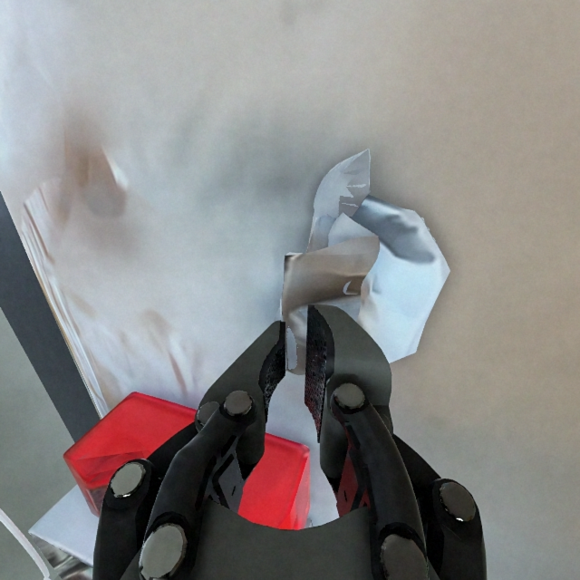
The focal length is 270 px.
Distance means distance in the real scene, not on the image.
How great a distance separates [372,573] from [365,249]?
8.9cm

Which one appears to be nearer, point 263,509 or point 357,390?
point 357,390

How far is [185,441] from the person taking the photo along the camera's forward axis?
82 mm

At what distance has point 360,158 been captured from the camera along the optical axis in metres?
0.111

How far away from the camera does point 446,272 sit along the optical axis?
13.2 cm

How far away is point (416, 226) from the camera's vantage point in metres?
0.124

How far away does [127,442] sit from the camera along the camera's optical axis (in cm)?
23.3

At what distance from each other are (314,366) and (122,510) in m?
0.069

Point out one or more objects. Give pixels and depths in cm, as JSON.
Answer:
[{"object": "white cable", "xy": [37, 560], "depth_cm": 20.1}]

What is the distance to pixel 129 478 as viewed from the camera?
7.0 centimetres

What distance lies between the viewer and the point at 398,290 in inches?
5.24

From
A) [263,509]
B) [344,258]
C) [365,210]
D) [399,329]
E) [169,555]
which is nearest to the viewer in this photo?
[169,555]

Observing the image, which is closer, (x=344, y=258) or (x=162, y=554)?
(x=162, y=554)

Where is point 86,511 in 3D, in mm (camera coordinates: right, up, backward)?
(-219, -238, -295)

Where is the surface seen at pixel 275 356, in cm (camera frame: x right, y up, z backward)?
(-0.6, -2.5, -10.4)

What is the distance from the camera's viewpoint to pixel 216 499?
0.220ft

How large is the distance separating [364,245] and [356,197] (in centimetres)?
2.3

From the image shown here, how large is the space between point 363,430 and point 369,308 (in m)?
0.085
